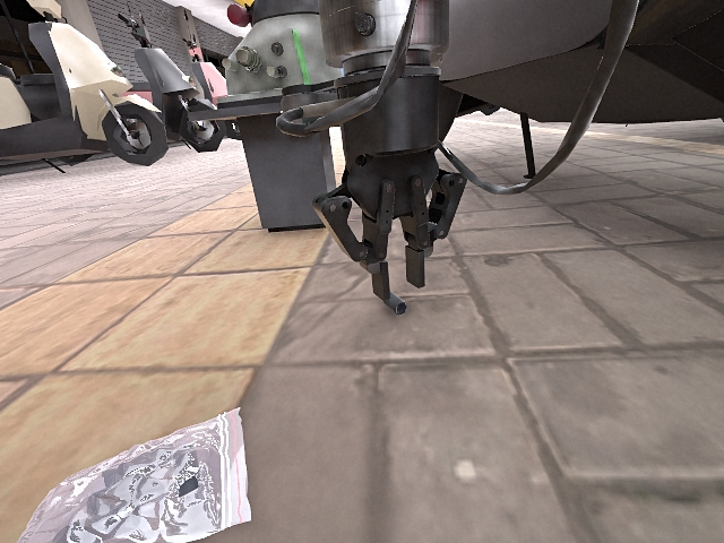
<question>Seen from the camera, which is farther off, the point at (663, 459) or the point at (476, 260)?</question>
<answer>point at (476, 260)</answer>
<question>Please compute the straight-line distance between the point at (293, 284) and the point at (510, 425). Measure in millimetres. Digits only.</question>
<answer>286</answer>
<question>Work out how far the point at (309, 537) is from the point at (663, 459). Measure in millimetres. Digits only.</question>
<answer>191</answer>
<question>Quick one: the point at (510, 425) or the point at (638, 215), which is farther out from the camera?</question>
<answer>point at (638, 215)</answer>
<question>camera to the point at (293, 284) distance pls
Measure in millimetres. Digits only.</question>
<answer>416</answer>
